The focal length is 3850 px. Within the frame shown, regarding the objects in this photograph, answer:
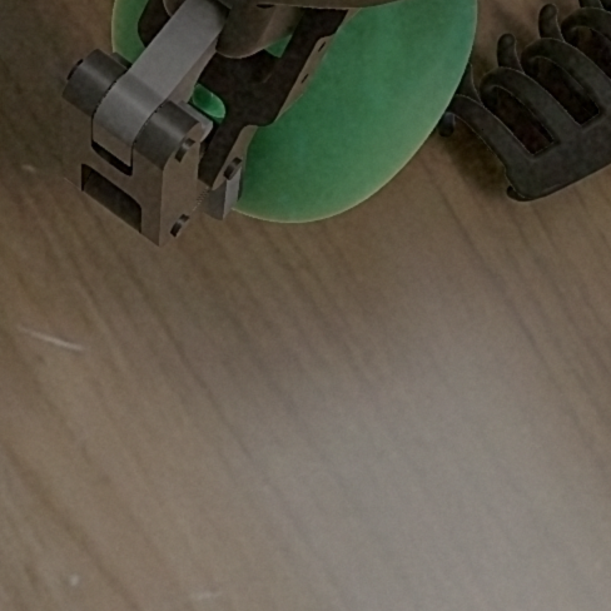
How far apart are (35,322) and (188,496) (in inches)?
2.13

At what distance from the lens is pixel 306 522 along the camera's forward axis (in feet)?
2.899

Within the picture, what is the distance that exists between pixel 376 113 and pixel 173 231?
0.058m

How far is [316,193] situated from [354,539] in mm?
108

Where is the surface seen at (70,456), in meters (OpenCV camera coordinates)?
(-0.054, 0.035, 0.885)

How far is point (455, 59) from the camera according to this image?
819mm

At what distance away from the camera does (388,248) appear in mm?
902

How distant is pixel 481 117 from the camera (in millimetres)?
881

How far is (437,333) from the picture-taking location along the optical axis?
89.7cm

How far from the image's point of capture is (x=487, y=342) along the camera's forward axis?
0.897 m

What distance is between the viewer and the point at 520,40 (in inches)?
36.12

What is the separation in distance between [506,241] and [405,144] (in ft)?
0.319

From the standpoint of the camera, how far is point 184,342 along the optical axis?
0.893 metres

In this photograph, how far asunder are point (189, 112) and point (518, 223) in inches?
7.42

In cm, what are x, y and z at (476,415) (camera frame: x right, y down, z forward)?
(4.0, 2.5, 89.3)

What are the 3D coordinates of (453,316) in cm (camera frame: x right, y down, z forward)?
(3.5, 0.2, 89.9)

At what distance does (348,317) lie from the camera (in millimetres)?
897
